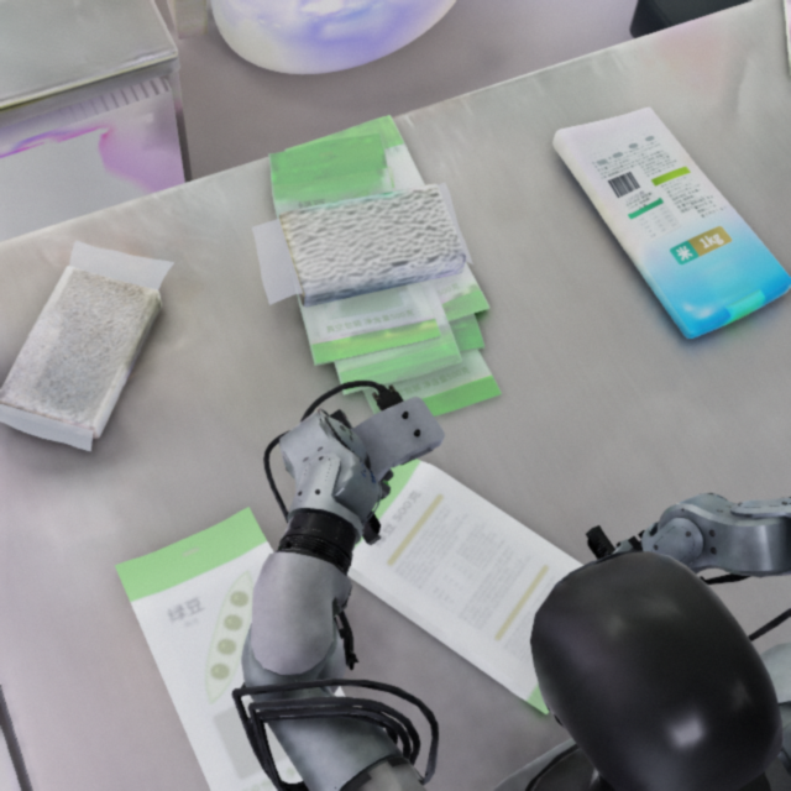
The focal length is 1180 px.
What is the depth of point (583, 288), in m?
1.32
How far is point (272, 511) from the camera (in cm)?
116.7
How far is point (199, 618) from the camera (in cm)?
104.3
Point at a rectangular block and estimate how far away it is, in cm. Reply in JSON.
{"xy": [68, 347], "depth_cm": 120.3}
